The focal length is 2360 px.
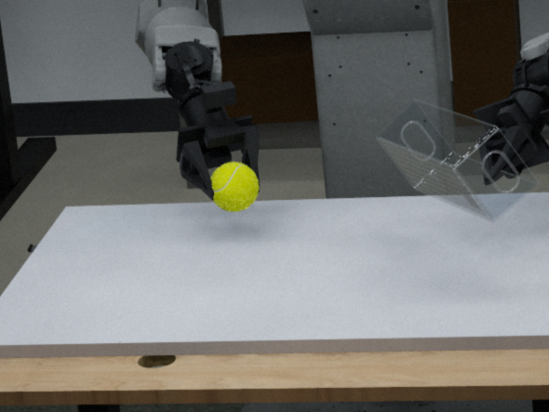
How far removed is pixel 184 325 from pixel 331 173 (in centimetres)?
69.2

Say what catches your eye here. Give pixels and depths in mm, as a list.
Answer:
- yellow tennis ball (232,185): 3108 mm
- clear plastic bin (420,132): 2952 mm

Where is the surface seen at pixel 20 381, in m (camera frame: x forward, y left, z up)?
(2.839, 0.306, -0.212)

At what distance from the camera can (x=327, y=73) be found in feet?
11.451

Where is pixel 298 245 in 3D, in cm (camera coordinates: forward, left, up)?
(313.6, -3.2, -5.2)

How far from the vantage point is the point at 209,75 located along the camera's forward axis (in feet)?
10.634

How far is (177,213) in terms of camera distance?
329.9 centimetres

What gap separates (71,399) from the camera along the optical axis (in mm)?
2803

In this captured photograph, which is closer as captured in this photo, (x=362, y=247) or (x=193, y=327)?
(x=193, y=327)

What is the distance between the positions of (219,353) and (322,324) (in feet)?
0.430

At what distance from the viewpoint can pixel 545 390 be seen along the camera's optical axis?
269.0 cm

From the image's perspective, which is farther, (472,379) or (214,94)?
(214,94)

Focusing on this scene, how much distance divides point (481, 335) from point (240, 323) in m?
0.306

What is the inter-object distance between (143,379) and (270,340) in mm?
160

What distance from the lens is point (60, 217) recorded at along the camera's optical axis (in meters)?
3.330

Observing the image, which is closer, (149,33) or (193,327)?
(193,327)

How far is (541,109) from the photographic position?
302.5 centimetres

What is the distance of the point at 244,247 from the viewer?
3145 millimetres
